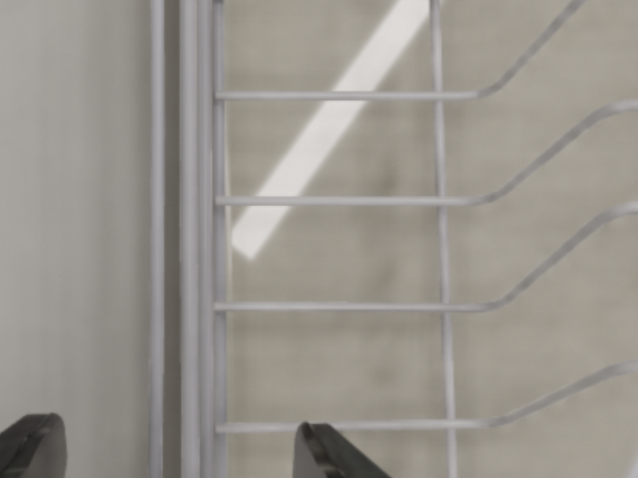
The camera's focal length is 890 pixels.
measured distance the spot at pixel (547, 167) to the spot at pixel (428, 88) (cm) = 4.7
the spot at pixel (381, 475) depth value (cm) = 11.5
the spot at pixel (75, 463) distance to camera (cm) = 28.8
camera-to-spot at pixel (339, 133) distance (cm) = 29.3
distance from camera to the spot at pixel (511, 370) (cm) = 29.8
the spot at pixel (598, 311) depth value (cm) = 30.5
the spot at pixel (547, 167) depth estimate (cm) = 30.5
